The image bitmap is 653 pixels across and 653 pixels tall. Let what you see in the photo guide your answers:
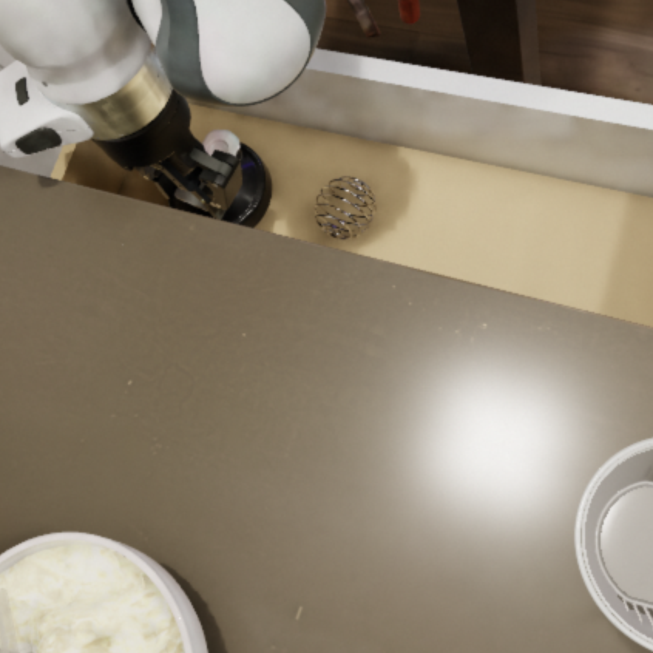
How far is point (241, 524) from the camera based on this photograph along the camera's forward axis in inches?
23.61

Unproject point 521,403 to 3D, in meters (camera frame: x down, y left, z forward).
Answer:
(0.046, -0.118, 0.574)

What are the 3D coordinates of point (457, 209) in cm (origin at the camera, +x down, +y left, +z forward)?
(-10.1, -11.2, 79.2)

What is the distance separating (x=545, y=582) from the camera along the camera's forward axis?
548mm

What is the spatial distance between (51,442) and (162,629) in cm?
16.7

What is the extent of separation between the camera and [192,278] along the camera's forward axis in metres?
0.648

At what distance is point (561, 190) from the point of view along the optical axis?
774 millimetres

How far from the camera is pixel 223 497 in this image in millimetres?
606

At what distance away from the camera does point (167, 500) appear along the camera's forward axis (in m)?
0.615

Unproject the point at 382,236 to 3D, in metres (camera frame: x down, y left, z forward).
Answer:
(-0.078, -0.048, 0.803)

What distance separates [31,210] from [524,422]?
15.43 inches

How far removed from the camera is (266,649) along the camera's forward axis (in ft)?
1.898

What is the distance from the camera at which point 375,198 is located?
81.3 centimetres

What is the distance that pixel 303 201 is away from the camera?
83.0cm
